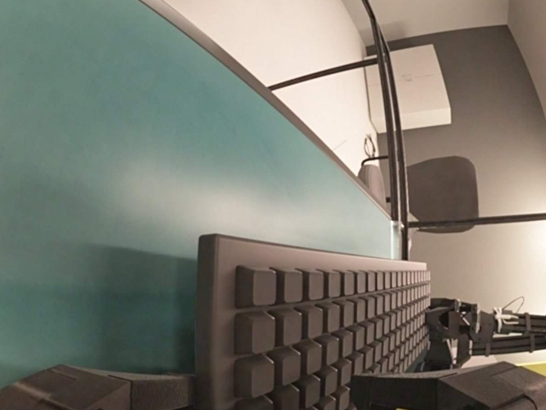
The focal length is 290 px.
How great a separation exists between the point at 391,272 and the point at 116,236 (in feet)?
0.704

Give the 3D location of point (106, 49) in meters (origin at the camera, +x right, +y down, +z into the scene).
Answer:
(-0.075, -0.070, 0.104)

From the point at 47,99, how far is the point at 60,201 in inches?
1.56

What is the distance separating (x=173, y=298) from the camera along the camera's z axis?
13.0cm

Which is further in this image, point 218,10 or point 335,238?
point 218,10

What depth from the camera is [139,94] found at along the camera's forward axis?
0.120 metres

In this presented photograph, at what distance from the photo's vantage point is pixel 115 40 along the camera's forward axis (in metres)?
0.107

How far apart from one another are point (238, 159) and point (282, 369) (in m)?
0.124

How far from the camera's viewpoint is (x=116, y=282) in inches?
4.17

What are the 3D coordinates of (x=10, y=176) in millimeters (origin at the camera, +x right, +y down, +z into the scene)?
(-90, -10, 72)

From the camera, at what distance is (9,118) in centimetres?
7.0

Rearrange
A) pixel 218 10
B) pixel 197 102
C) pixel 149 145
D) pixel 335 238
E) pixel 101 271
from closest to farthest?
1. pixel 101 271
2. pixel 149 145
3. pixel 197 102
4. pixel 335 238
5. pixel 218 10

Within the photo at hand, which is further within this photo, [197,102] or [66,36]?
[197,102]

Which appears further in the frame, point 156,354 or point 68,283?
point 156,354

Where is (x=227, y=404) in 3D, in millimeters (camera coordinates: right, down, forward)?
(-18, 78, 95)

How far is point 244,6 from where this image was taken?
4.887 ft

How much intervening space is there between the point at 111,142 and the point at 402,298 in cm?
27.0

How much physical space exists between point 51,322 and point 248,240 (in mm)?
86

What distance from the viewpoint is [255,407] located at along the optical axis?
0.316 feet

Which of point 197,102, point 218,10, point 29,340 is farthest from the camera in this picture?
point 218,10

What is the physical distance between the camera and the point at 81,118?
0.315 feet

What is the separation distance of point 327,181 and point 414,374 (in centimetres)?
24.5

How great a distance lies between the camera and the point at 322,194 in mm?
293
